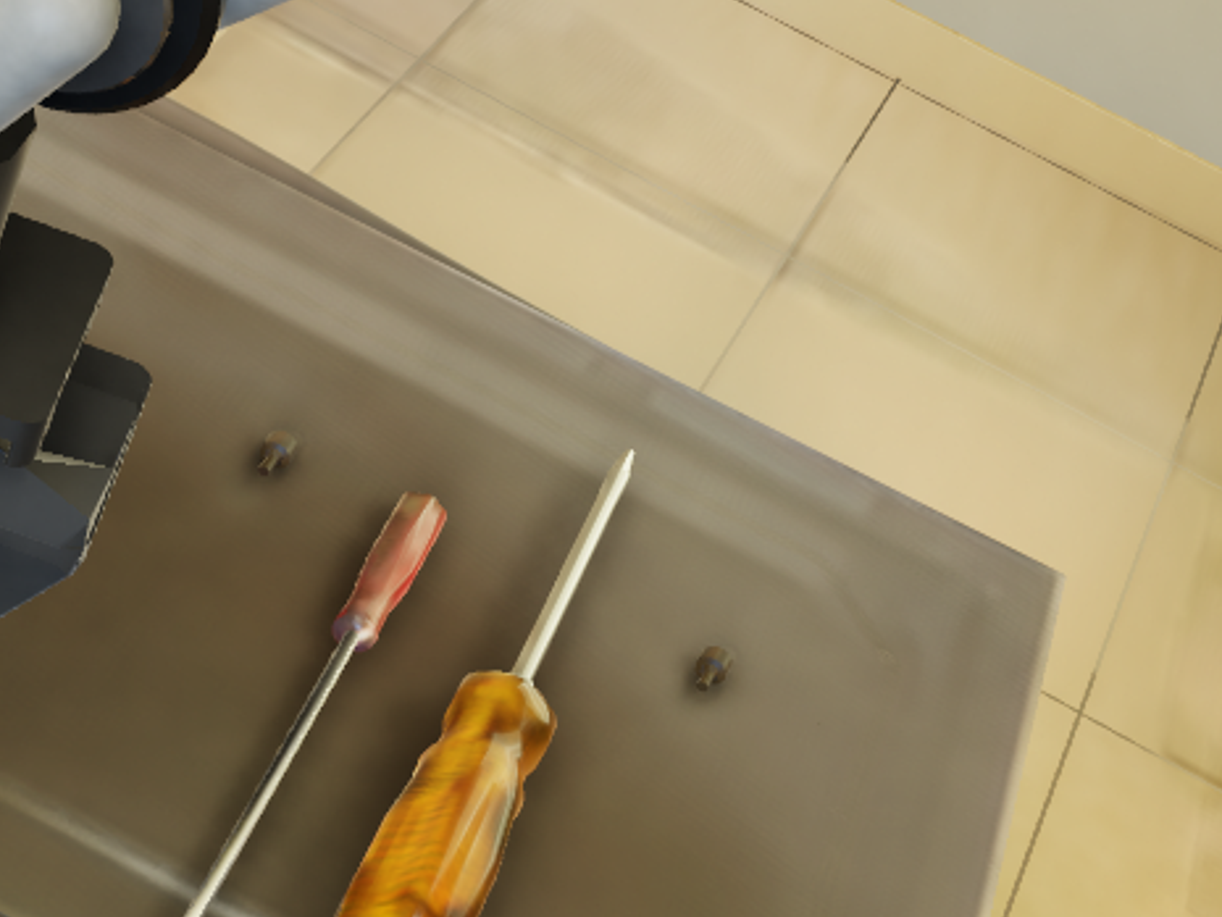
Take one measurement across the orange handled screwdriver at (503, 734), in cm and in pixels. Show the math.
Actual span ≈ 2.7 cm
Edge pixels: (449, 707), (543, 754)
Span in the image = √((543 − 449)² + (754 − 707)²) = 105 px
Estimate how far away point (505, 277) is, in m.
2.426
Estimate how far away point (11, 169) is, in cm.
59.0
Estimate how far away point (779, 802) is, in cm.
79.1
